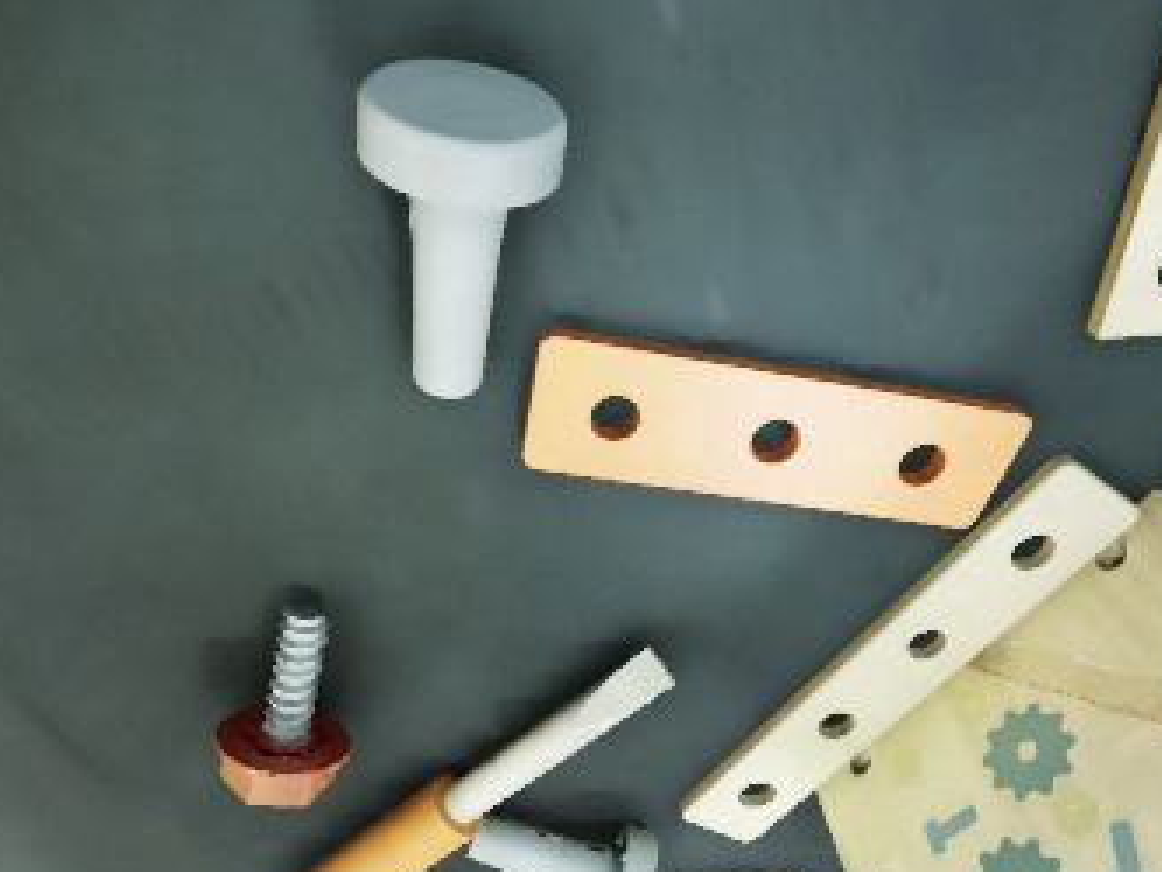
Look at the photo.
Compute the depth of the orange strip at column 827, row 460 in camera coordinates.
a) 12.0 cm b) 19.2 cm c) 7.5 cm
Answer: b
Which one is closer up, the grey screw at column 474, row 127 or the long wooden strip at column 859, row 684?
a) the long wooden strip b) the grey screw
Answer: b
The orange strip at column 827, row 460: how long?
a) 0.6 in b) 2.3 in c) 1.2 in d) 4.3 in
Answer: d
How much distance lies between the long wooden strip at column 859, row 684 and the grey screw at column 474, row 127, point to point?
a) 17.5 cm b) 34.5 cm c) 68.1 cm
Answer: a
